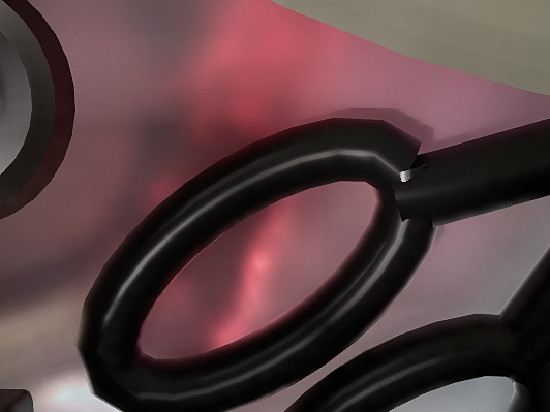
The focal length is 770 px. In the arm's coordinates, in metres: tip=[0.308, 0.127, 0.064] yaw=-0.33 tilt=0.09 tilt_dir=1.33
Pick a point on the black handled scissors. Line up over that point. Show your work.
Black handled scissors: at (525, 168)
Where the gripper would land: (339, 395)
Error right in the image ≈ 0.026 m
Error up in the image ≈ 0.035 m
Image right, in the arm's axes = (cos(yaw), sin(yaw)) = (cos(-0.33), sin(-0.33)) = (0.946, -0.324)
Image up, in the arm's axes = (-sin(yaw), cos(yaw)) = (0.324, 0.946)
Move = error right × image right + error up × image up = 0.026 × (0.946, -0.324) + 0.035 × (0.324, 0.946) = (0.036, 0.025) m
New position = tip + move = (0.308, 0.127) + (0.036, 0.025) = (0.344, 0.152) m
Length of the move = √(0.036² + 0.025²) = 0.044 m
Already lined up (within 0.02 m)? 0.044 ≥ 0.02, so no
